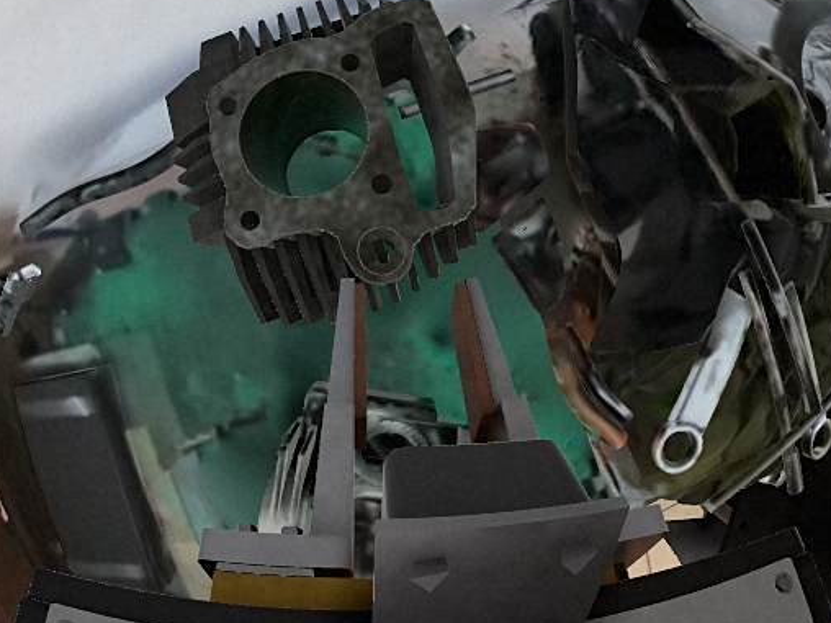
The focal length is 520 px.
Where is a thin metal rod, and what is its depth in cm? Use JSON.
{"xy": [771, 352], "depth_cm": 23.4}
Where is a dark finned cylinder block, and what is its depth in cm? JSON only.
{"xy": [236, 103], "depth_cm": 21.5}
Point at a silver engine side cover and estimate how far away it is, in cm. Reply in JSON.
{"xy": [758, 26], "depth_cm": 19.6}
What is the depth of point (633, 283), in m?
0.251
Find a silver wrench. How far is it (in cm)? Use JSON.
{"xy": [712, 367], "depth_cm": 24.6}
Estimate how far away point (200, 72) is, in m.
0.219
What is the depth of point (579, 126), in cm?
26.3
